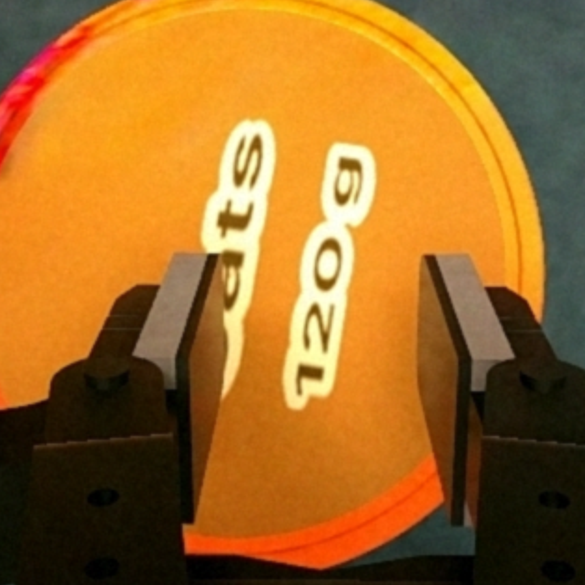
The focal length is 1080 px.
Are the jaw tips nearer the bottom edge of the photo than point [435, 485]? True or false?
False.

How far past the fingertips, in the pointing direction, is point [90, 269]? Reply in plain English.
0.032 meters along the approach axis.

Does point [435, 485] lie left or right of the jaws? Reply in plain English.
Right, no doubt.

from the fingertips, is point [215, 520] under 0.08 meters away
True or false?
True

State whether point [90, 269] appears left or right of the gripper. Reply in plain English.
left

